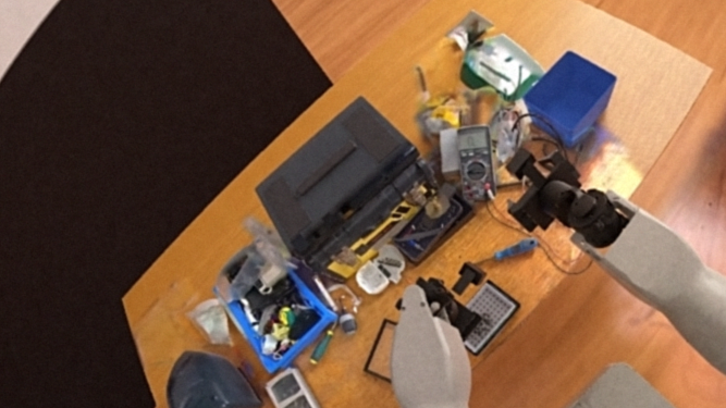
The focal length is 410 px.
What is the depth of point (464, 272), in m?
0.695
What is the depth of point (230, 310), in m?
0.955
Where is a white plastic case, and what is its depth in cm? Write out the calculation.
Pixel: (377, 285)
Edges: (364, 289), (400, 253)
Size in pixels = sqrt((400 - 364)**2 + (289 - 253)**2) = 51 px
True size ~ 12.6 cm
Depth = focal length * true size / size in pixels = 410 * 12.6 / 51 = 101.3 cm
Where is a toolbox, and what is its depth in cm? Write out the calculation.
Pixel: (366, 182)
Edges: (286, 246), (408, 139)
Size in pixels = sqrt((408 - 286)**2 + (246 - 139)**2) = 162 px
True size ~ 35.0 cm
Depth = focal length * true size / size in pixels = 410 * 35.0 / 162 = 88.6 cm
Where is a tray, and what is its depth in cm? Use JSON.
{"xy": [418, 254], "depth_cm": 92.9}
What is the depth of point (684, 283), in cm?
40.4
